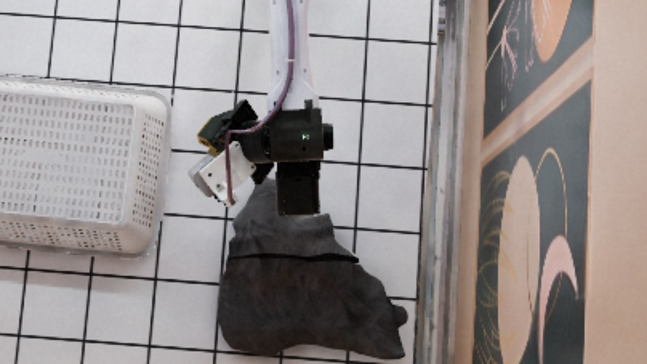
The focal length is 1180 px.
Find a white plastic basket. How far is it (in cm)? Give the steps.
Pixel: (125, 242)
Opposite edges: (45, 251), (62, 80)
Span in the image = sqrt((62 - 45)^2 + (251 - 80)^2) = 172 px
Physical span ≈ 26.9 cm
Depth = focal length * physical span / span in the image = 1180 * 26.9 / 172 = 184.5 cm
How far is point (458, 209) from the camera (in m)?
1.862
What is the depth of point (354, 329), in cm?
173.3
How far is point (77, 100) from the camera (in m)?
1.754
